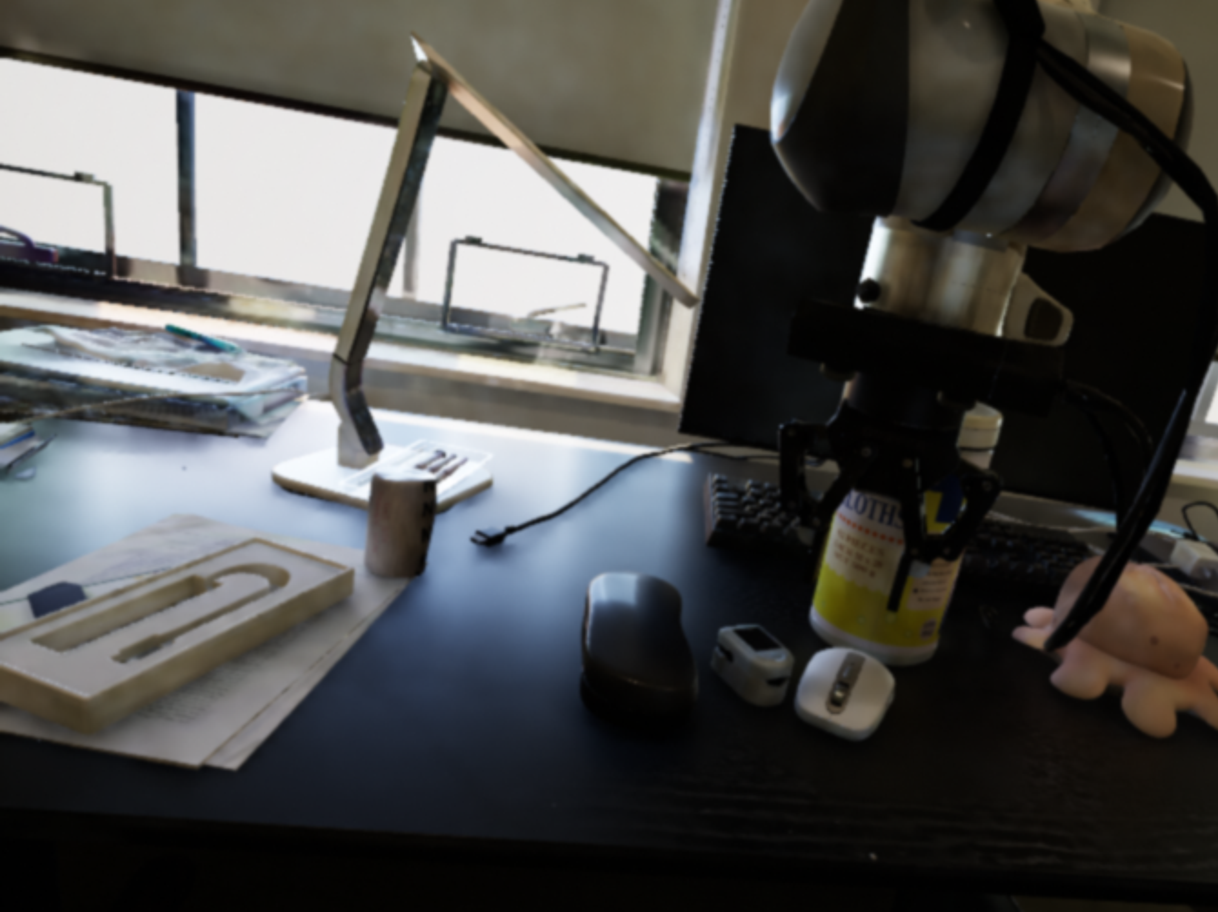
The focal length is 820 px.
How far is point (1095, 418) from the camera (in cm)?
45.5
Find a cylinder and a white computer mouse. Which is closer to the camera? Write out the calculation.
Cylinder: at (411, 493), depth ≈ 63.1 cm
White computer mouse: at (851, 698), depth ≈ 54.6 cm
Compare the depths: 54.6 < 63.1
Answer: white computer mouse
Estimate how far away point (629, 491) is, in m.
0.963
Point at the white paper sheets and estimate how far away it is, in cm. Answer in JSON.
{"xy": [271, 680], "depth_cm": 49.2}
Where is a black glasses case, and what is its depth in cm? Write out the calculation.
Position in the image: (646, 636)
Opposite edges: (581, 651), (690, 651)
Size in pixels = 690 − 581 = 109 px
Actual size ≈ 7.0 cm
Distance from the camera = focal length × actual size ÷ size in pixels = 820 × 7.0 ÷ 109 = 52.7 cm
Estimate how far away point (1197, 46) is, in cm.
123.9
